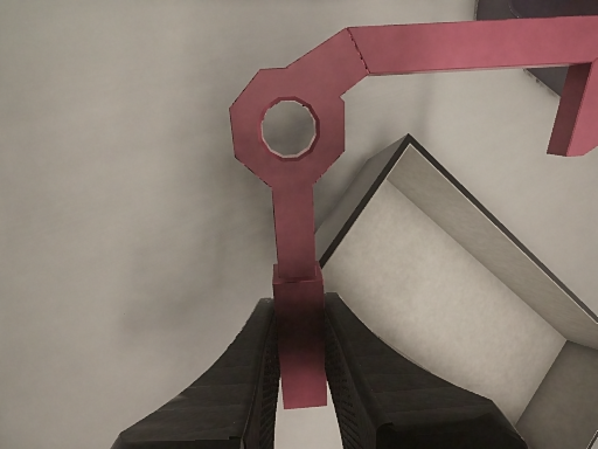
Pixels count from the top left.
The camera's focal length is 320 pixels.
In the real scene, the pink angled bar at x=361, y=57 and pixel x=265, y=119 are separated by 10 cm, point to point.
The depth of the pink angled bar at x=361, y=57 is 8 cm.
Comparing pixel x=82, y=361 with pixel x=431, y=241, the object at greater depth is pixel x=431, y=241.
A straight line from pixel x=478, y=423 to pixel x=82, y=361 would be 19 cm long.
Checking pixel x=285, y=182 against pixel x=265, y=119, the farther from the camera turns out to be pixel x=265, y=119.
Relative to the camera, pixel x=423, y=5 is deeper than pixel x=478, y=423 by 15 cm.
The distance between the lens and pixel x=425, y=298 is 21 cm.
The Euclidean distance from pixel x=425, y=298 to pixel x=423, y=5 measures 19 cm.
